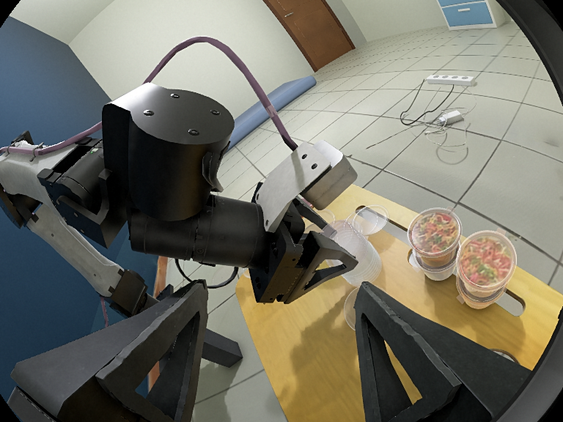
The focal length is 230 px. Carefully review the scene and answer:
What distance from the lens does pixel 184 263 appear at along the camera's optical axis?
3.614ft

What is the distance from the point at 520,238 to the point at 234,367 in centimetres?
75.1

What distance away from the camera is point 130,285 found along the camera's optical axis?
0.351 metres

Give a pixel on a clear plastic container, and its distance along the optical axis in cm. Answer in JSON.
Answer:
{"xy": [378, 220], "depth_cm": 28.6}

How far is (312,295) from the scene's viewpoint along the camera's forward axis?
0.961 ft

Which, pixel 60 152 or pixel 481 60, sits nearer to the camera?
pixel 60 152

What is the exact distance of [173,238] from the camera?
0.149m

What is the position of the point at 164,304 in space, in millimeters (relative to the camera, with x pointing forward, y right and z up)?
(66, -39, -31)

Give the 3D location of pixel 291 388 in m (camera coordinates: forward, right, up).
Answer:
(0.211, 0.011, -0.204)

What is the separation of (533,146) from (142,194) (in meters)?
0.863

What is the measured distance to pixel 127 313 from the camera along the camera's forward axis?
1.123ft

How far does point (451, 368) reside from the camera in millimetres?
32

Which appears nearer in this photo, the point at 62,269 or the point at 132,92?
the point at 132,92

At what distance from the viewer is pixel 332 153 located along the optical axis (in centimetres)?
15.8

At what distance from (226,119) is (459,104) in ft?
3.351

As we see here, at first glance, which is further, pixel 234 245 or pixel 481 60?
pixel 481 60

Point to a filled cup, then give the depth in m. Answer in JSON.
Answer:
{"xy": [431, 235], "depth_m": 0.177}

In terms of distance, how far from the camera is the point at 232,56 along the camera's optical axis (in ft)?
0.502

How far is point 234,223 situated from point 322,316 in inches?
6.89
